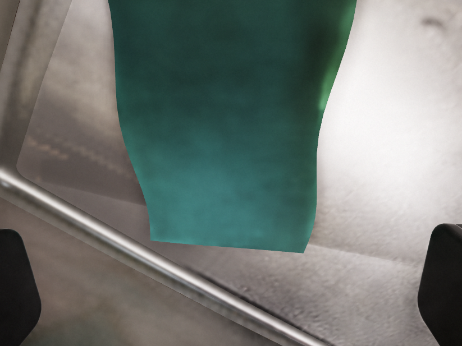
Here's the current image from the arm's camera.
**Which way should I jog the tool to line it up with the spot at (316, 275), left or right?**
Right.

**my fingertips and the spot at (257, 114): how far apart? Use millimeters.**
About 53 mm.

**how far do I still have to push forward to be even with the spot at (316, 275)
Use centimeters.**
About 7.7 cm.

